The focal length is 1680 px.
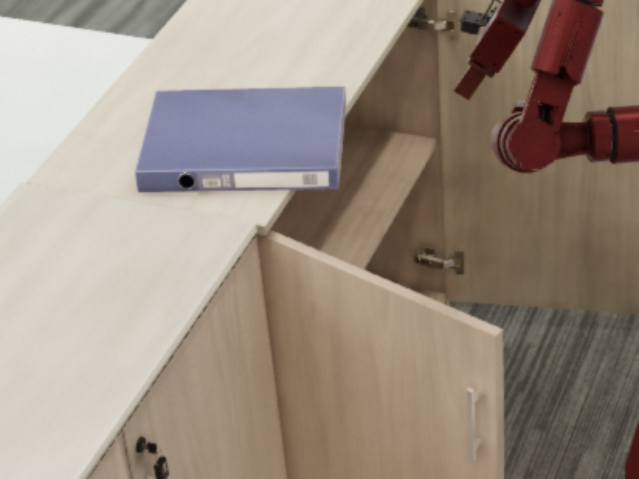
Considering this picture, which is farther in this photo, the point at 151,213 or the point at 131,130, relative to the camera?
the point at 131,130

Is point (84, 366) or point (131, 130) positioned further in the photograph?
point (131, 130)

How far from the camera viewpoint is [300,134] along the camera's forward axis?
8.747ft

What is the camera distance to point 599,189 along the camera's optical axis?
11.198 feet

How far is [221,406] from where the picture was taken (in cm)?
253.2

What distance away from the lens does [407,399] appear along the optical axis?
2542mm

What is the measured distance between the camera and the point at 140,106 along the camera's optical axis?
9.313 feet

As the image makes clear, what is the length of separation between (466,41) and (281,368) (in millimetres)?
879

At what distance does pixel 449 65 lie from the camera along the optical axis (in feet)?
10.843

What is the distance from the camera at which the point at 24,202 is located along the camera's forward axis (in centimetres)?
263.7

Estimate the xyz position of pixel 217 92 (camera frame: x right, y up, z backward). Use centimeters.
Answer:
(-16.8, 24.3, -278.4)

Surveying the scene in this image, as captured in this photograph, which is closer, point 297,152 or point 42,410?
point 42,410

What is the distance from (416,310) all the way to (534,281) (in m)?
1.217

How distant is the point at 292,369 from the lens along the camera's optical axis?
8.854ft

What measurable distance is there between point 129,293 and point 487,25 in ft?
2.170

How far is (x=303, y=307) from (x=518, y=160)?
617 millimetres

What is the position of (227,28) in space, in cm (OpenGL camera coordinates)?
(-16.5, 37.8, -302.6)
